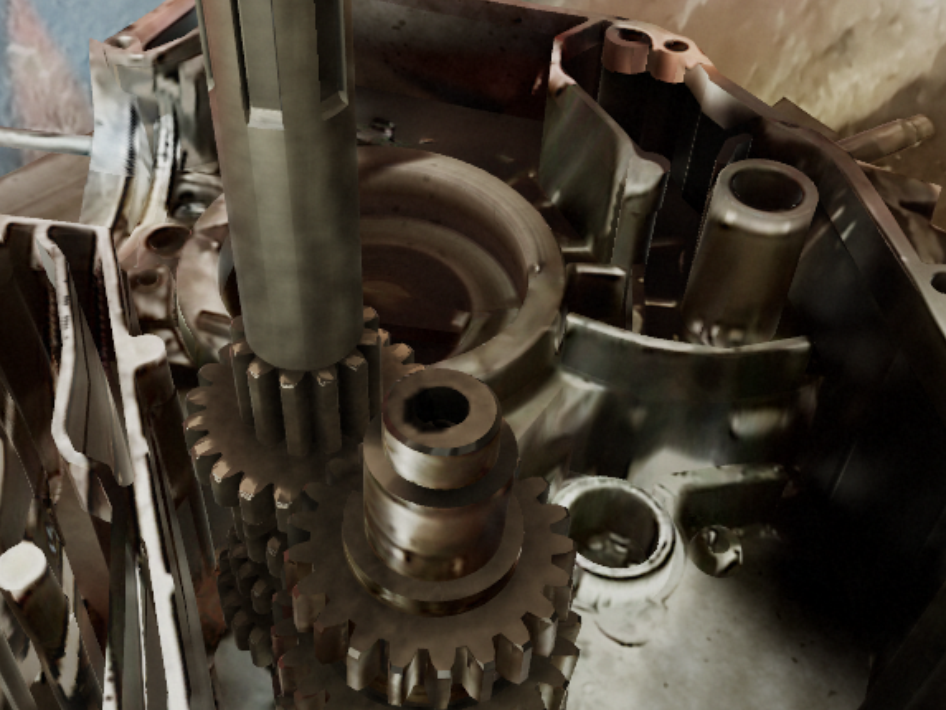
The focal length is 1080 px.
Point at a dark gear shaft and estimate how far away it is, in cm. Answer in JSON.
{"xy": [420, 648], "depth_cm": 14.6}
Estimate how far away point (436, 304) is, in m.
0.304
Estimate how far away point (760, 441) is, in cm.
29.3
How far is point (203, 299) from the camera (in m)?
0.281
